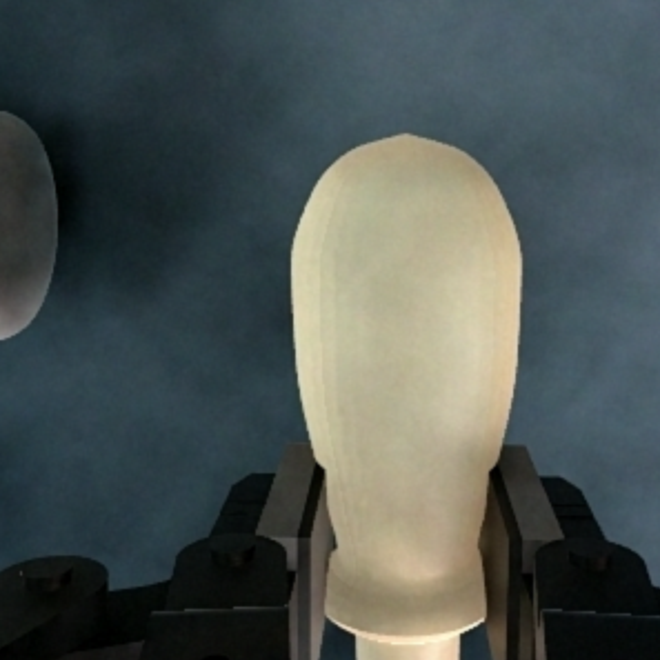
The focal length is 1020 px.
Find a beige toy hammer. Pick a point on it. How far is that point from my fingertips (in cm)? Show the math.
Where the fingertips would meet: pixel (405, 523), depth ≈ 15.0 cm
Beige toy hammer: pixel (410, 374), depth ≈ 13.0 cm
Ahead = object depth - fingertip depth = 13.0 - 15.0 = -2.0 cm
Right of the fingertips ≈ 0.0 cm
Down from the fingertips ≈ -2.5 cm
Total distance = √(ahead² + right² + down²) = √((-2.0)² + 0.0² + (-2.5)²) = 3.2 cm
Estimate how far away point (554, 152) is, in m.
0.176
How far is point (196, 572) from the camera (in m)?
0.107
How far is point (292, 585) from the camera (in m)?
0.115
